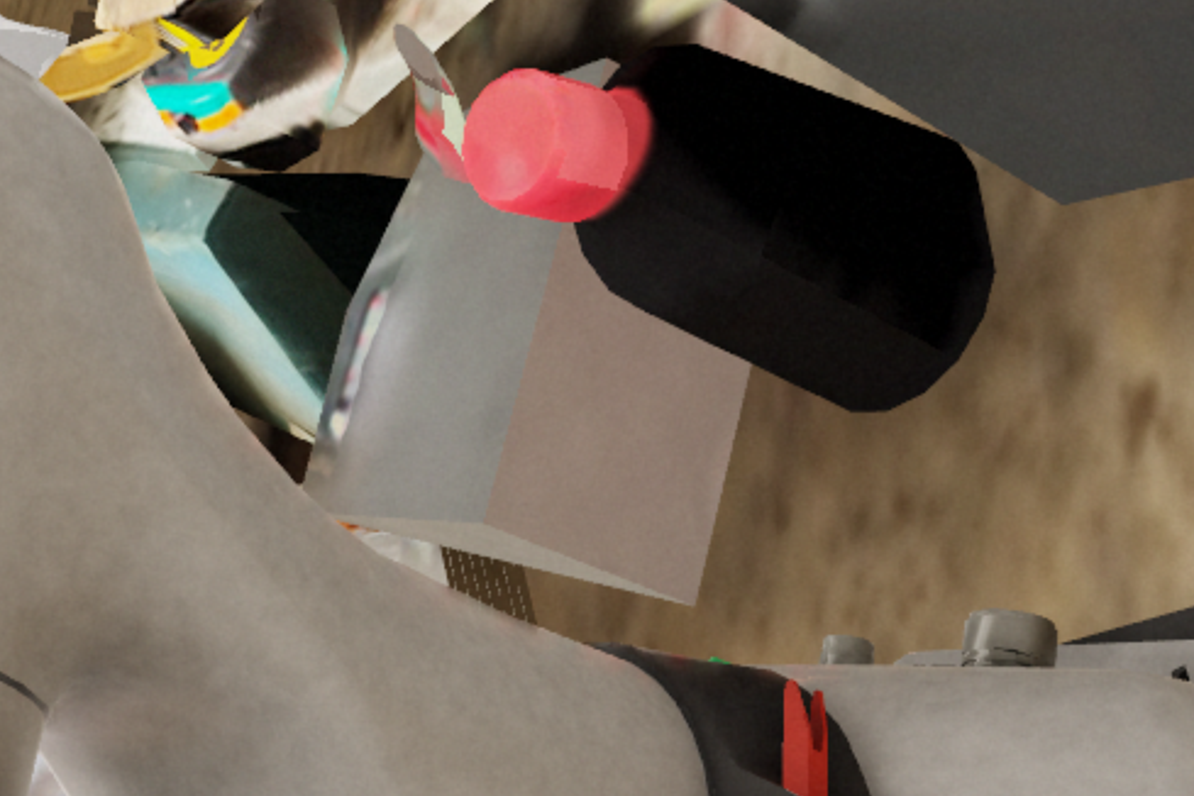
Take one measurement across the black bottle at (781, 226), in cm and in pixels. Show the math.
Physical size ≈ 8.4 cm
Edges: (725, 351), (840, 97)
Size in pixels = sqrt((840 - 725)^2 + (351 - 97)^2) = 279 px
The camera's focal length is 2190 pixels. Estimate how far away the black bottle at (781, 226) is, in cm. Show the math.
Distance = focal length * physical size / size in pixels = 2190 * 8.4 / 279 = 65.9 cm
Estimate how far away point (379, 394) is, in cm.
74.1
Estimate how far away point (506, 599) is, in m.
0.785
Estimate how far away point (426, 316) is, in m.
0.737
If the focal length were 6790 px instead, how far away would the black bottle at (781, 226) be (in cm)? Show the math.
Distance = focal length * physical size / size in pixels = 6790 * 8.4 / 279 = 204.4 cm
